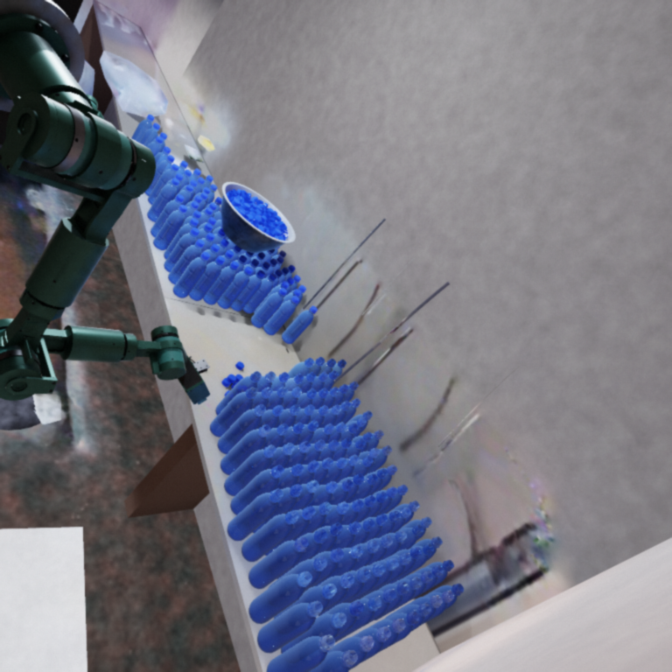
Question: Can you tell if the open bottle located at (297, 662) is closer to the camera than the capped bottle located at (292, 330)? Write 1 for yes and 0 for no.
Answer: 1

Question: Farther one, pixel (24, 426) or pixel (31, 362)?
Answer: pixel (24, 426)

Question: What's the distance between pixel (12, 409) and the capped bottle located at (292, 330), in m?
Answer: 1.27 m

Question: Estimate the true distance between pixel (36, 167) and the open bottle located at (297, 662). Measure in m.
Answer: 1.05 m

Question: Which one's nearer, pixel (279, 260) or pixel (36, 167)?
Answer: pixel (36, 167)

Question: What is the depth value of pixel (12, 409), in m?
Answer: 2.21 m

